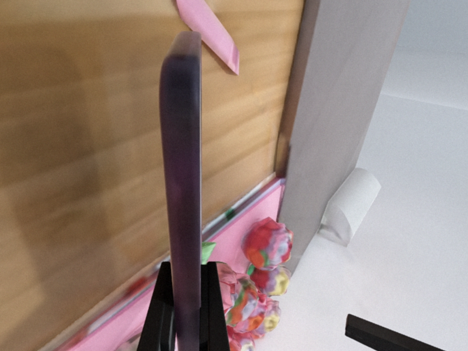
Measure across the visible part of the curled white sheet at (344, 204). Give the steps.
Physical size ≈ 6.6 cm
Opposite edges: (332, 197), (364, 216)
Size in pixels = √((364 - 332)² + (216 - 197)²) = 37 px
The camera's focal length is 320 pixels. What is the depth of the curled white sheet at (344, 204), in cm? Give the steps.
Depth = focal length · physical size / size in pixels = 320 · 6.6 / 37 = 57.1 cm
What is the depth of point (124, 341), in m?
0.22
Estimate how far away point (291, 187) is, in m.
0.38
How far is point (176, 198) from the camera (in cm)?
9.2
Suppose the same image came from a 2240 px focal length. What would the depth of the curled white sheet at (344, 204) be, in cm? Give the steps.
Depth = focal length · physical size / size in pixels = 2240 · 6.6 / 37 = 399.6 cm
